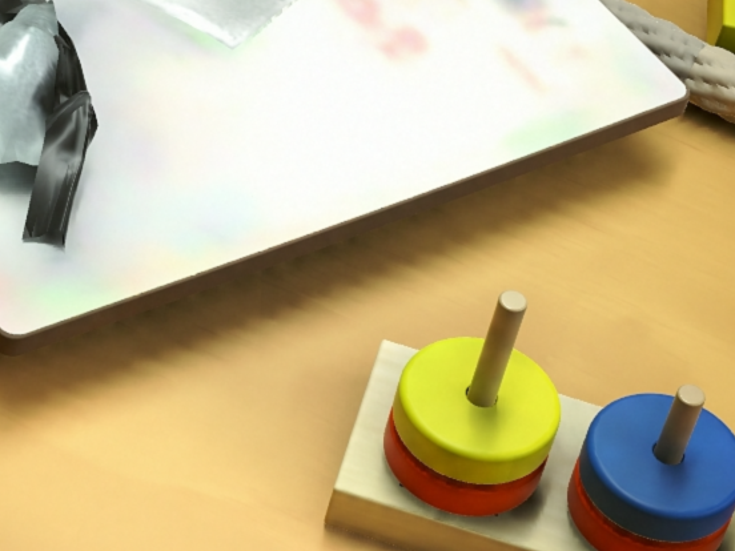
Input: How far is the blue ring at pixel column 671, row 499 to the yellow ring at pixel column 533, row 426 in centimetres? Roughly is fine. Digits only.
Output: 3
Input: So is the yellow ring at pixel column 533, row 426 further from the camera than 180 cm, would you say?
Output: no
Input: What's the distance from my viewpoint to the blue ring at pixel column 671, row 499 in centimetres? Roughly is fine. Digits only.
Output: 72
Input: depth of point column 386, row 95
I need it in centimetres. Roughly is fine. Digits only.
Output: 81
Input: What distance is point column 84, row 373 from the camera at in centimetres? Roughly is fine. Digits only.
Output: 75
Input: How far away from the viewer does point column 384, row 517 sit in centimetres? Roughly is fine. Digits only.
Output: 73
